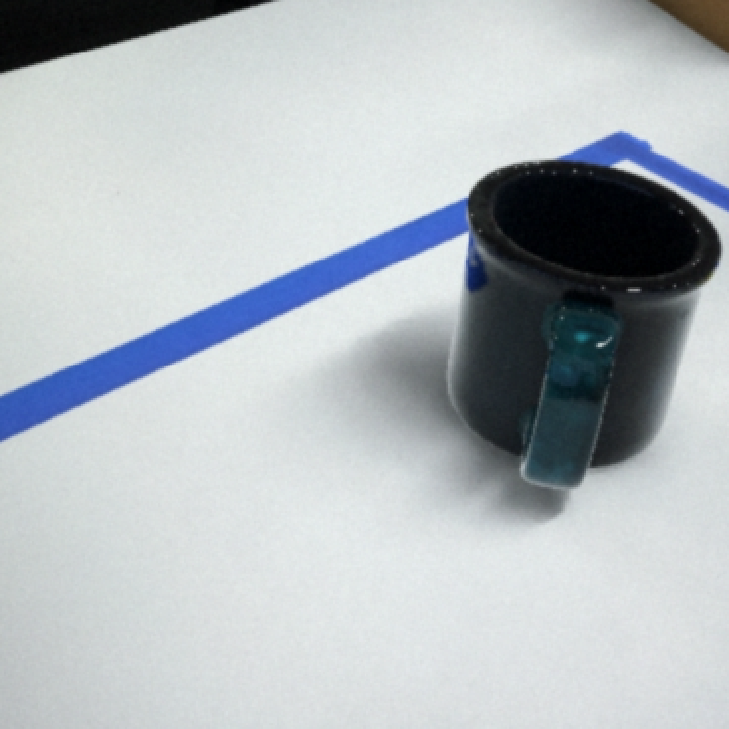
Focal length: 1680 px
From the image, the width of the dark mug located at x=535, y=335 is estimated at 4 in.
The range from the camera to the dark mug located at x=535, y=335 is 26 in.
